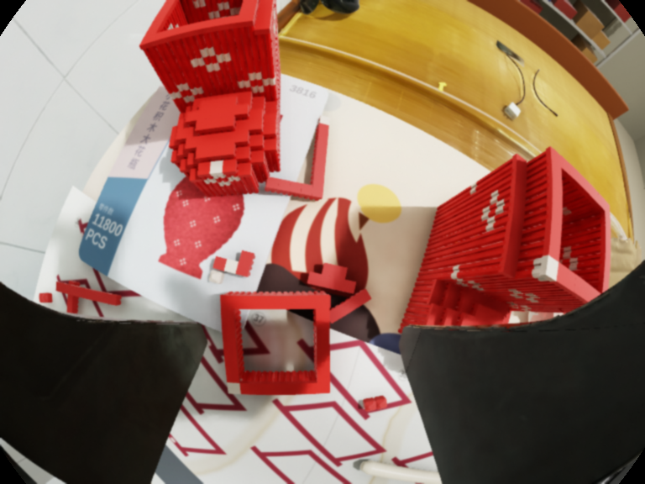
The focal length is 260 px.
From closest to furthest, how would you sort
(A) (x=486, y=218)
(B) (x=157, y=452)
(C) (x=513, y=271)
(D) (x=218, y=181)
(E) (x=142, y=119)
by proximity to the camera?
(B) (x=157, y=452) → (C) (x=513, y=271) → (A) (x=486, y=218) → (D) (x=218, y=181) → (E) (x=142, y=119)

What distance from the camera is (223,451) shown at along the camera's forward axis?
129 mm

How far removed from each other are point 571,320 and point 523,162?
3.83 inches

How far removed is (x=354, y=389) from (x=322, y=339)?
4.8 cm

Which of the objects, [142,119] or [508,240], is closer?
[508,240]

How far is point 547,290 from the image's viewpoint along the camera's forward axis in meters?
0.08

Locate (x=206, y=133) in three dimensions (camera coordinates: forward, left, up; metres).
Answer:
(0.119, 0.060, 0.056)

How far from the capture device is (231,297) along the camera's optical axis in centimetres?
12.4

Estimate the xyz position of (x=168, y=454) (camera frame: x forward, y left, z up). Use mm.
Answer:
(123, 111, -153)

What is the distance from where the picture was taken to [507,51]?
68.0cm

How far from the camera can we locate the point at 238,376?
0.12m

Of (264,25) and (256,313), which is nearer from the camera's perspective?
(264,25)

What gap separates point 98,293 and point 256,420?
13.5cm

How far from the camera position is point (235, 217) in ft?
0.51

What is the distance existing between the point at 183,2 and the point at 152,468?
0.21 metres

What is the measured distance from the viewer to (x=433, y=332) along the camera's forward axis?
0.226ft

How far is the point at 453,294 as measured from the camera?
0.415 ft
